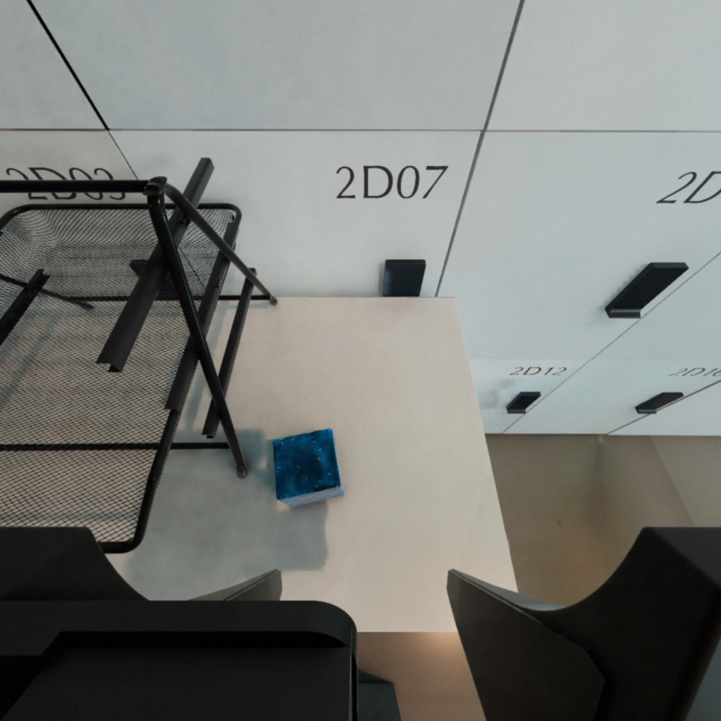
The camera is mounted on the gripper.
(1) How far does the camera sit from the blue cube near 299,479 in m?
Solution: 0.281
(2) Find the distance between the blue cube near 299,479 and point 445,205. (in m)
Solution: 0.352
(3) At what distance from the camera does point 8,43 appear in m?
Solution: 0.258
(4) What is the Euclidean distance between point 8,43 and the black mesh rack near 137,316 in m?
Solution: 0.297
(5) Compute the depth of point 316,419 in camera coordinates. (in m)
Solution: 0.374
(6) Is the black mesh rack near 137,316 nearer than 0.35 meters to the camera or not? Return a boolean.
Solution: true
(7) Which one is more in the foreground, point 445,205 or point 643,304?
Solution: point 445,205
